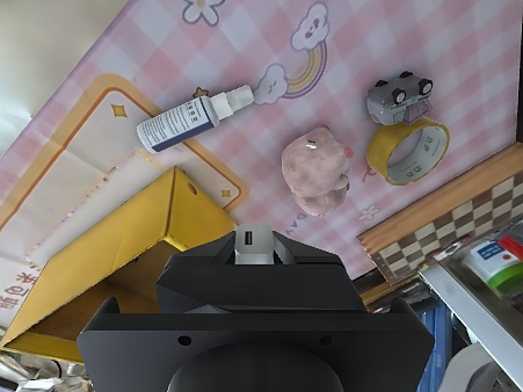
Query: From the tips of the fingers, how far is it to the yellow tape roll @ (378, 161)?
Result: Approximately 222 mm.
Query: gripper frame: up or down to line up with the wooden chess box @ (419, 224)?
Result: Down.
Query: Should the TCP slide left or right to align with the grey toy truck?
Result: Right.
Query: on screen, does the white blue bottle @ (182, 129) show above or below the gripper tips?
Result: Above.
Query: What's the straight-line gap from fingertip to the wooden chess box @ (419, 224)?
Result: Approximately 342 mm.
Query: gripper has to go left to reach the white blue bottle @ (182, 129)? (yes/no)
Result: Yes.
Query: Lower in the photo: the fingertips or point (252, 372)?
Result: Point (252, 372).
